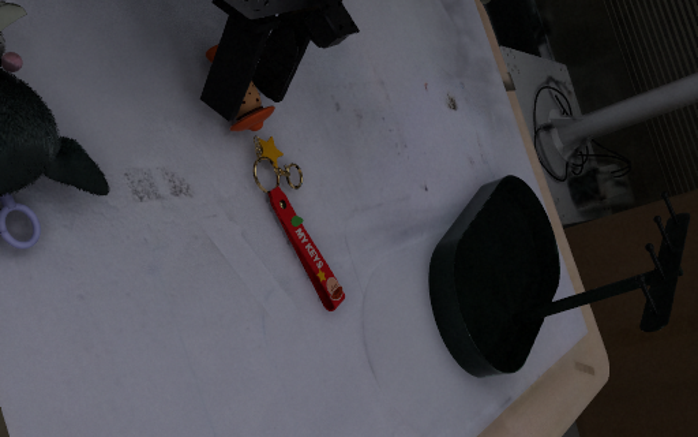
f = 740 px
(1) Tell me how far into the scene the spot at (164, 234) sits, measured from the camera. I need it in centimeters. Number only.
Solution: 49.1
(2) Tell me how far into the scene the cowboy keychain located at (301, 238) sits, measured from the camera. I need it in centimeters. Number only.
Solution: 58.6
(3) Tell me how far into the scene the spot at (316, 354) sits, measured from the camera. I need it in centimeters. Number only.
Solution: 57.3
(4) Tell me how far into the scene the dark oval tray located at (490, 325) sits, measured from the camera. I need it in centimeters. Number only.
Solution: 79.7
